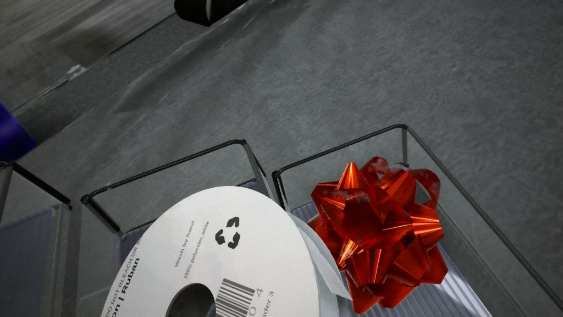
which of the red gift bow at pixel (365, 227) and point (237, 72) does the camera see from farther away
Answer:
Point (237, 72)
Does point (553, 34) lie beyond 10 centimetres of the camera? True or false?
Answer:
True
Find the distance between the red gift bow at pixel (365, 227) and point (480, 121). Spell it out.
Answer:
Twelve centimetres
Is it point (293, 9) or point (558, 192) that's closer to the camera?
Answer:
Point (558, 192)
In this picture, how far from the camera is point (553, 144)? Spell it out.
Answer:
Nineteen centimetres
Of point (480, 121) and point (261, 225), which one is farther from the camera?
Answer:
Point (480, 121)
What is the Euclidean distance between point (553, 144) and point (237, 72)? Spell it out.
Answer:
Twenty-two centimetres
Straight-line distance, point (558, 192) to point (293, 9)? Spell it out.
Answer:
Twenty-seven centimetres
